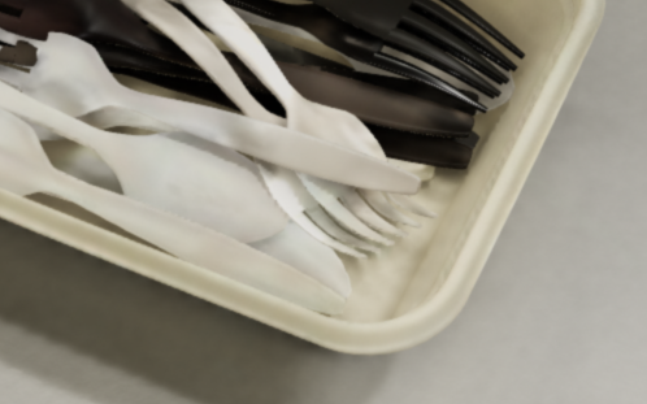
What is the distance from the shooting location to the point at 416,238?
0.398m

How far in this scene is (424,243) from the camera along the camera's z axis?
395 mm

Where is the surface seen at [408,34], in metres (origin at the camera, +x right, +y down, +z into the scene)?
(0.025, -0.049, 0.400)

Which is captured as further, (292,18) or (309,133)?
(292,18)

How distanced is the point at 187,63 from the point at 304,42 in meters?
0.043

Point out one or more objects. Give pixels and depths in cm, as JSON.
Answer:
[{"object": "white plastic fork", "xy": [85, 85], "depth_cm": 40.7}, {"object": "black plastic fork", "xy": [91, 14], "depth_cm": 41.7}, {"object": "white plastic spoon", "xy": [142, 168], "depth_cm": 39.4}]

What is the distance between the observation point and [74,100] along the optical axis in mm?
407

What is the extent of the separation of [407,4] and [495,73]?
1.31 inches

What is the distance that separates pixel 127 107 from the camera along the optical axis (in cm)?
40.2

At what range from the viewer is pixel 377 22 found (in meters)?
0.402

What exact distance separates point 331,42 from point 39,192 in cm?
9.7

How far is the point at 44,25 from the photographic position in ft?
1.366

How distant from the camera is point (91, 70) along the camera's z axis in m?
0.407

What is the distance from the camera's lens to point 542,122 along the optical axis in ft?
1.180

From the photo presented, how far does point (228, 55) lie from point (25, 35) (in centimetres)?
6.0

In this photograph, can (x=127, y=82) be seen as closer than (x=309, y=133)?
No

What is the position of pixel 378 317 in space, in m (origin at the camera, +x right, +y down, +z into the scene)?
(0.015, 0.032, 0.383)

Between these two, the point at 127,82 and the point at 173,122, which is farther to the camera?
the point at 127,82
